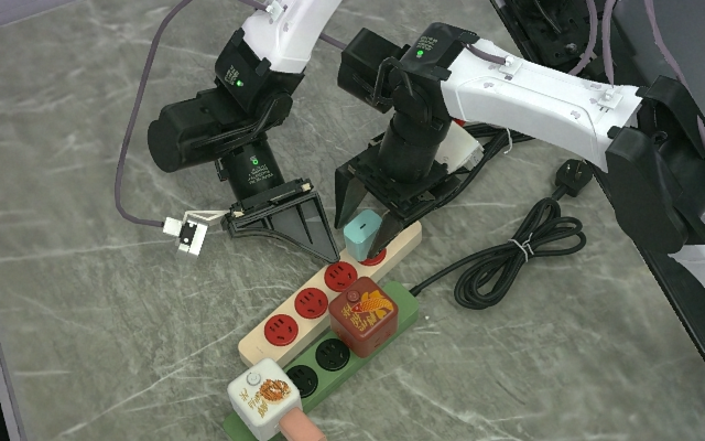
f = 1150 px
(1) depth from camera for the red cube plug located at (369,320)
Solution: I'd say 1.18 m.
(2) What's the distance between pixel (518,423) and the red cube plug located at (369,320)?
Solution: Estimated: 0.20 m.
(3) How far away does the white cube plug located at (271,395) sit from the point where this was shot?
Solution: Depth: 1.14 m.
